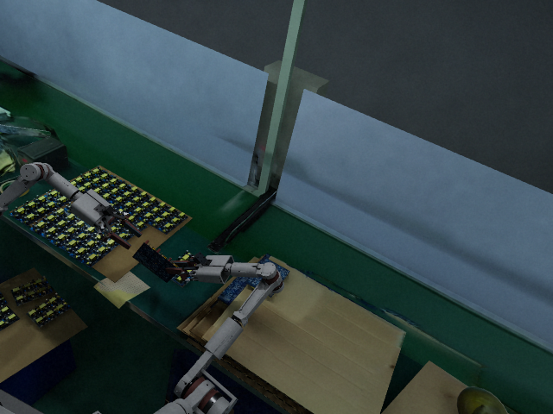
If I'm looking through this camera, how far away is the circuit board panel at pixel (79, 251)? 1.32 m.
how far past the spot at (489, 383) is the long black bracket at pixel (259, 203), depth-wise 0.45 m.
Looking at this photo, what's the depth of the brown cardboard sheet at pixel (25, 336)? 1.51 m.
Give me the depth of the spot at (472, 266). 1.46 m.
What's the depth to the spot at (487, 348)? 1.39 m.
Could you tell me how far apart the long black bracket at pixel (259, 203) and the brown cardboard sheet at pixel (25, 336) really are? 1.06 m.
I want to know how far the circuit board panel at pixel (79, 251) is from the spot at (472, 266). 1.42 m.
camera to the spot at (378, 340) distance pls 1.20 m.
